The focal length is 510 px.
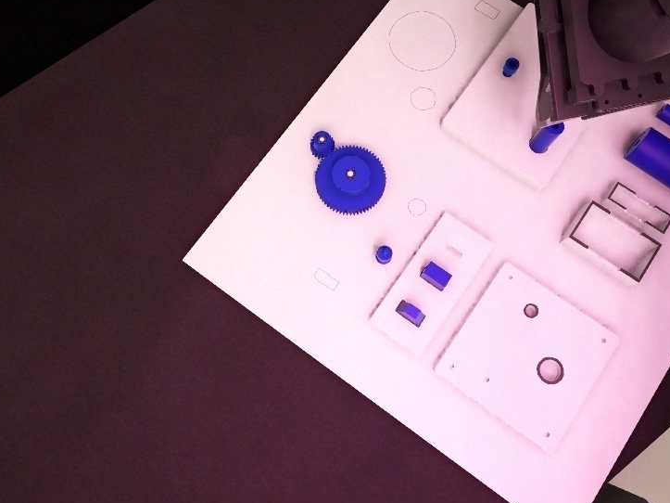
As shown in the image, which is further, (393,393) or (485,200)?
(485,200)

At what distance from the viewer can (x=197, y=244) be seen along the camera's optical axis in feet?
1.473

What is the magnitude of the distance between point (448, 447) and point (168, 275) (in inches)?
10.84

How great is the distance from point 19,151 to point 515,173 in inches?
17.71

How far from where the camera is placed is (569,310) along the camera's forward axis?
0.424 meters

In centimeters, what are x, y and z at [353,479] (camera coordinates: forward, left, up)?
(41.1, -1.5, -18.3)

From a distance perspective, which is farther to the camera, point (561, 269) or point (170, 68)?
point (170, 68)

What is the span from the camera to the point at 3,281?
0.451 metres

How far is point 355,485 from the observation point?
0.410 metres

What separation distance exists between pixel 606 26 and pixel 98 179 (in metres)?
0.413

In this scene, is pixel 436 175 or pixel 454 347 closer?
pixel 454 347

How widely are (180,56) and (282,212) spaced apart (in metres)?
0.189

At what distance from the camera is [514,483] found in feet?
1.322

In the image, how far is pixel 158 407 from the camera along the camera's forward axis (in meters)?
0.426

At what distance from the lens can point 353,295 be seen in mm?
437

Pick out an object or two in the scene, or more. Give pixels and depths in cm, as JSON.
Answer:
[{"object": "large blue cylinder", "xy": [661, 161], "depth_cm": 43.1}]

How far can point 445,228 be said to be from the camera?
44.0 cm

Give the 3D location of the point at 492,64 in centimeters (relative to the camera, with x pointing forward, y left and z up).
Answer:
(46.9, -14.4, 17.0)
